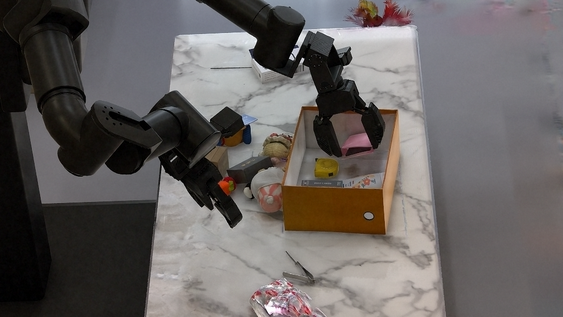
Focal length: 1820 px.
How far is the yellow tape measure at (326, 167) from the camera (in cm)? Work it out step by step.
Actual size ≈ 5.0 cm
Opposite edges: (315, 167), (338, 167)
Apparent size = 338 − 315 = 23 px
Distance from the camera = focal length × actual size / apparent size = 1820 × 5.0 / 23 = 395.7 cm
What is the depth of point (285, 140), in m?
3.915
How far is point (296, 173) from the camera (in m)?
3.900
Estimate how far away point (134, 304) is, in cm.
383.4
